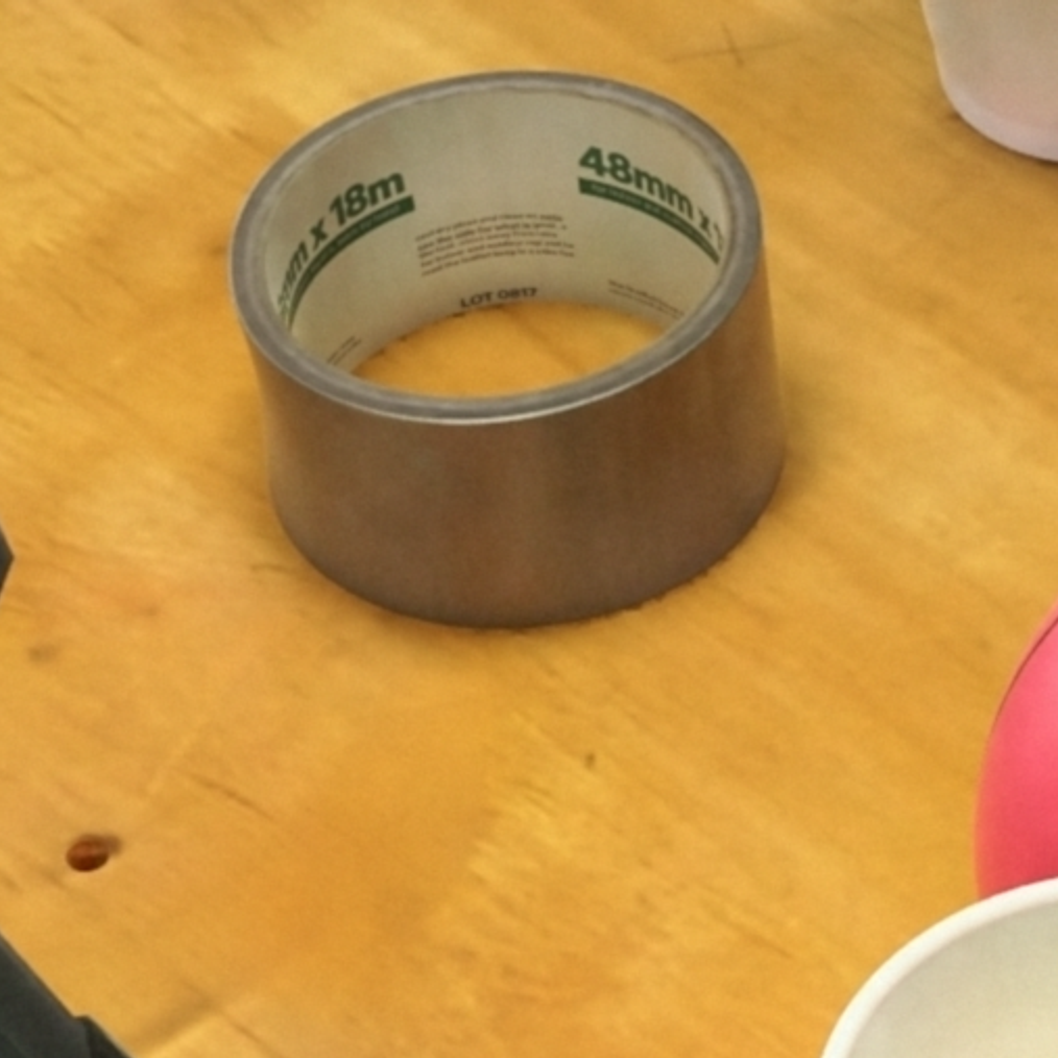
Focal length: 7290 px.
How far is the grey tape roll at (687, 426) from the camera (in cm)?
122.2
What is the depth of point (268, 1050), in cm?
118.1
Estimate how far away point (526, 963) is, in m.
1.19
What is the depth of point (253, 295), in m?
1.23
